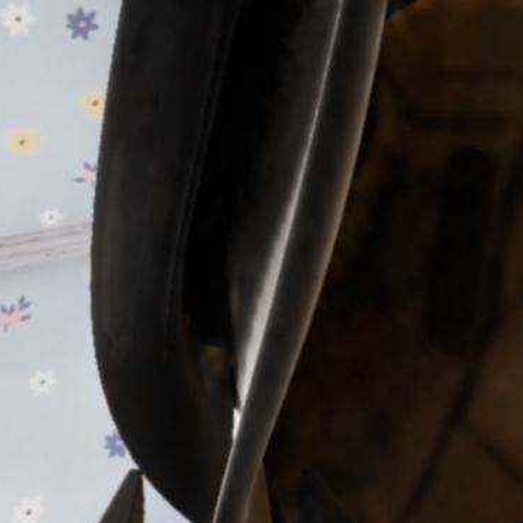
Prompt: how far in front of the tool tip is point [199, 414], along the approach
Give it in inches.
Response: 1.7 in or so.

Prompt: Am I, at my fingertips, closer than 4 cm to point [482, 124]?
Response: nope

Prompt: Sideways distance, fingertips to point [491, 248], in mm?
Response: My estimate is 54 mm to the right.

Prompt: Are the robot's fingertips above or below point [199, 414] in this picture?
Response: In the picture, the robot's fingertips are below point [199, 414].

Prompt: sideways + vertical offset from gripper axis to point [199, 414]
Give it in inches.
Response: It's 0.2 in to the left and 0.7 in down in the gripper's frame.

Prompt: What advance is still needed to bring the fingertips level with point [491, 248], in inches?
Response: Approximately 0.3 in.

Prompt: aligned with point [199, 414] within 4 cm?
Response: yep

